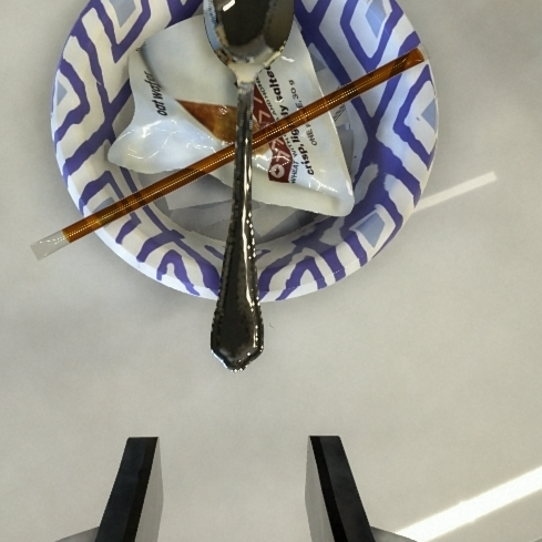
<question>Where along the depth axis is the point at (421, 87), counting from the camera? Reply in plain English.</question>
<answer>Around 19.7 centimetres.</answer>
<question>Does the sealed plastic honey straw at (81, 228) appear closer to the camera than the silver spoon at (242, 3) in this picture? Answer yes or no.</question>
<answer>Yes</answer>
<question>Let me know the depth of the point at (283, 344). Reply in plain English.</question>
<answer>Roughly 21.5 centimetres.</answer>
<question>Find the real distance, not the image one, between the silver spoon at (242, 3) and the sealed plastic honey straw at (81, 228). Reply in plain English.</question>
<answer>Looks like 11.3 centimetres.</answer>
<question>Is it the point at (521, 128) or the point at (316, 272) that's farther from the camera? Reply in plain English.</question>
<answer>The point at (521, 128), I'd say.</answer>
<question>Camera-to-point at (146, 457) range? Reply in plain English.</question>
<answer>Its depth is about 10.3 centimetres.</answer>
